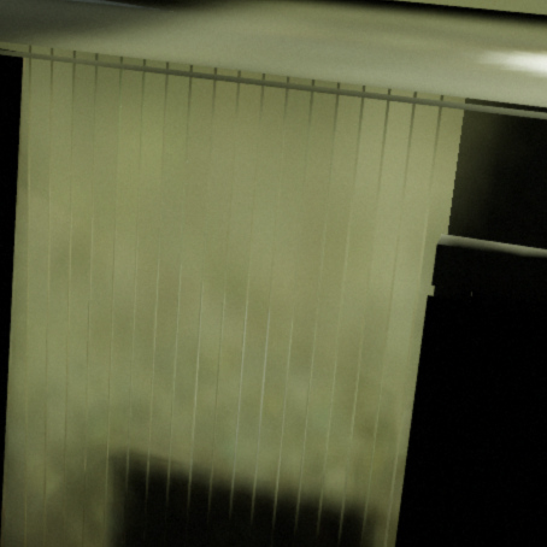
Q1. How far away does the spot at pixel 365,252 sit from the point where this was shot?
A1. approx. 3.84 meters

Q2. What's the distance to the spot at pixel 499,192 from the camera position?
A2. approx. 3.66 meters

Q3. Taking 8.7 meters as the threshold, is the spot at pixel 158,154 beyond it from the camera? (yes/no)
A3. no

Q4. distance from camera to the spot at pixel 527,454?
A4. approx. 3.57 meters

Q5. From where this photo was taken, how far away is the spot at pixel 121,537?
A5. approx. 4.45 meters

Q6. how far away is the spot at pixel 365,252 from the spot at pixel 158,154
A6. approx. 0.78 meters

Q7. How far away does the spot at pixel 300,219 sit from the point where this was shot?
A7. approx. 3.86 meters

